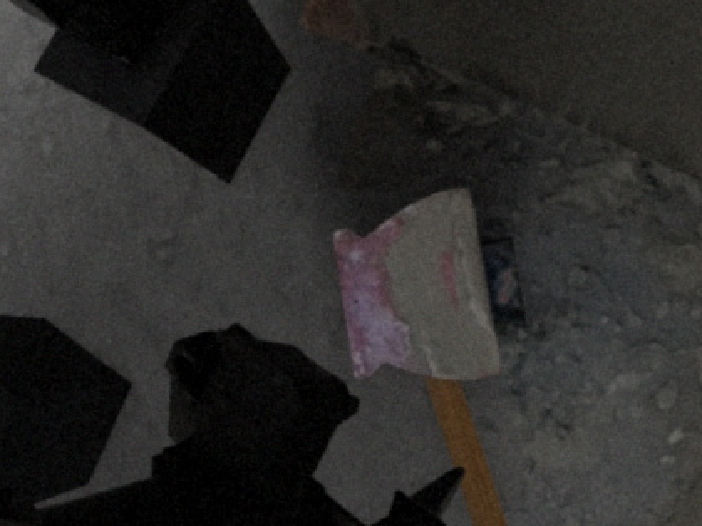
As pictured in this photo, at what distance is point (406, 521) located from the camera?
0.223 meters

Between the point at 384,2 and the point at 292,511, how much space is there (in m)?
0.425

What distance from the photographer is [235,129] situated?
55.7cm

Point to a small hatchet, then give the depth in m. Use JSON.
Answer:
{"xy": [486, 506], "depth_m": 0.501}

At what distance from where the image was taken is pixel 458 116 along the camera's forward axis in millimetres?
562

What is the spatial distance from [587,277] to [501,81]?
0.668 ft

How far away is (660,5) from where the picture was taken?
0.301 metres

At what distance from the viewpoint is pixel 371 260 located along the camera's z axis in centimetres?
53.4

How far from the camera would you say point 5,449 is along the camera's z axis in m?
0.426

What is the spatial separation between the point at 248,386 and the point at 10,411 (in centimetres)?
31.2

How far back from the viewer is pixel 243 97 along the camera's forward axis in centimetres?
54.1

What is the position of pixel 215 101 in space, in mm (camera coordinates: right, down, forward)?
(-121, -141, 497)

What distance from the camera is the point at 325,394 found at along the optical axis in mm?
220

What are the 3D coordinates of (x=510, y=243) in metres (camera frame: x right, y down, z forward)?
(0.146, -0.016, 0.528)
